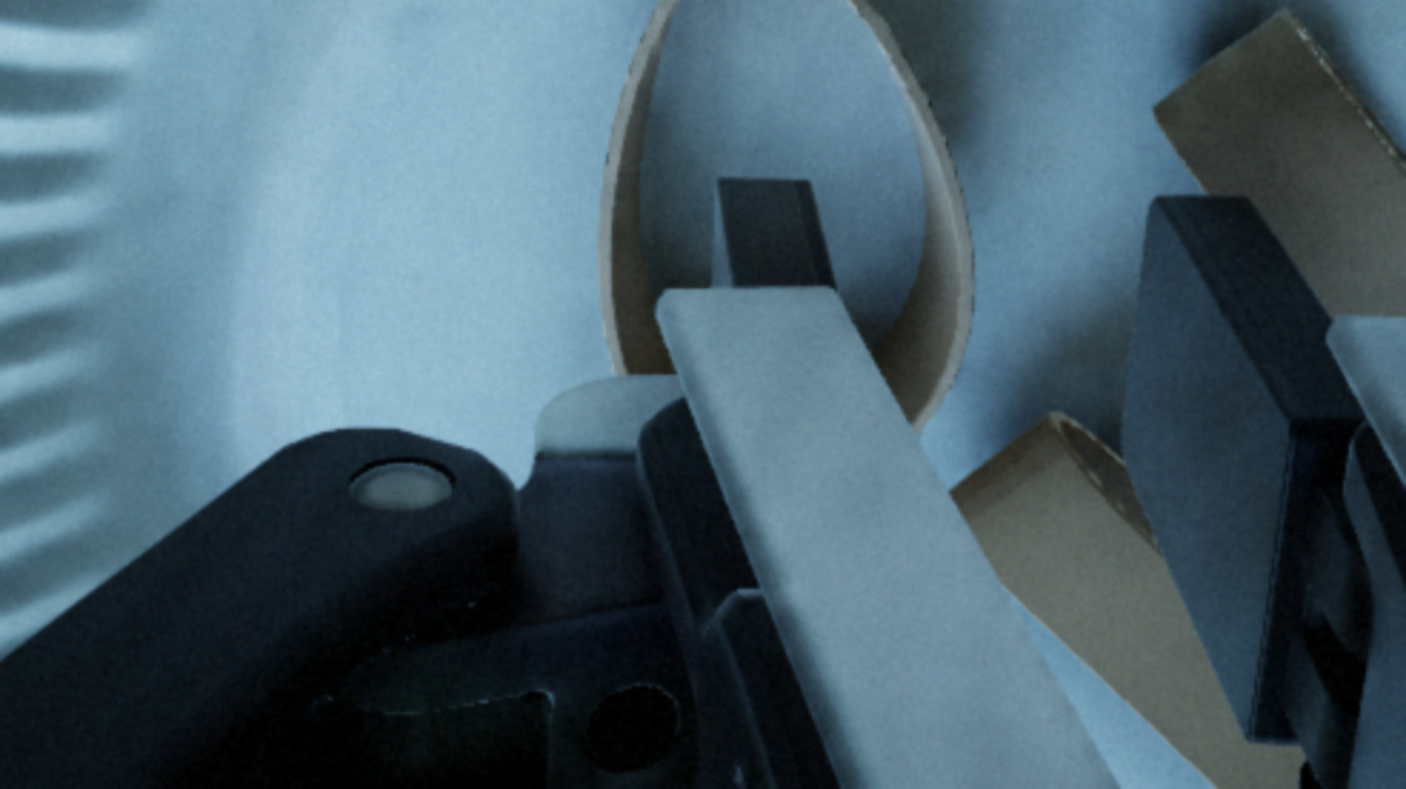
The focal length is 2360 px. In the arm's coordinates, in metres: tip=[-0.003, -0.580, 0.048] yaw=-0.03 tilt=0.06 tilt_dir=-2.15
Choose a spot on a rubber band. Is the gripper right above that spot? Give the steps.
Rubber band: pixel (635, 338)
Going straight down, the gripper lands at: (947, 230)
Gap right in the image ≈ -0.025 m
Gap up in the image ≈ -0.011 m
Image right, in the arm's axes = (cos(yaw), sin(yaw)) = (cos(-0.03), sin(-0.03)) = (1.000, -0.030)
Image up, in the arm's axes = (-sin(yaw), cos(yaw)) = (0.030, 1.000)
Move = gap right × image right + gap up × image up = -0.025 × (1.000, -0.030) + (-0.011) × (0.030, 1.000) = (-0.025, -0.010) m
New position = tip + move = (-0.003, -0.580) + (-0.025, -0.010) = (-0.028, -0.590) m
Length of the move = √((-0.025)² + (-0.010)²) = 0.027 m
Lined up (within 0.02 m)? 0.027 ≥ 0.02, so no
